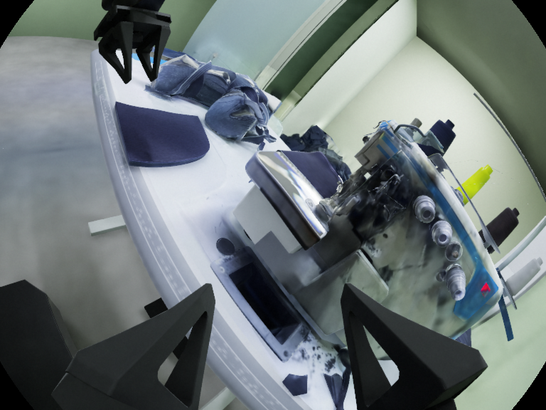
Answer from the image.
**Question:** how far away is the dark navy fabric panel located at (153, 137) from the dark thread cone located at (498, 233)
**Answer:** around 71.3 centimetres

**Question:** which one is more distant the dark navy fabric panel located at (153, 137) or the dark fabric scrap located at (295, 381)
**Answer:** the dark navy fabric panel

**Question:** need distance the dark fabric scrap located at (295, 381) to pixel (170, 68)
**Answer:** around 56.8 centimetres

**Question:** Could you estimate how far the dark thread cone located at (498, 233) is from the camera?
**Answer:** around 29.9 centimetres

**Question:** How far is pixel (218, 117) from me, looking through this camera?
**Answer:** around 41.6 centimetres

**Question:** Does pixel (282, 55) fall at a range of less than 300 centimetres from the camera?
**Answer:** yes

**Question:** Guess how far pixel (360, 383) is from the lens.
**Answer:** around 6.6 centimetres

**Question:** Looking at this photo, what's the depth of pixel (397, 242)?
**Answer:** around 20.3 centimetres

